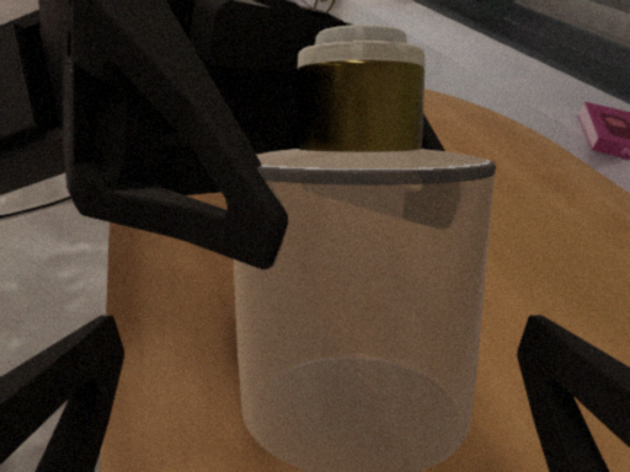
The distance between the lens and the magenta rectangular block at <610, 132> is 76.7 cm.
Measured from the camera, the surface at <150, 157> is 13.8 cm away.
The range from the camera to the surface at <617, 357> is 30.9 cm.
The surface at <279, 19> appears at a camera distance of 15.4 cm.
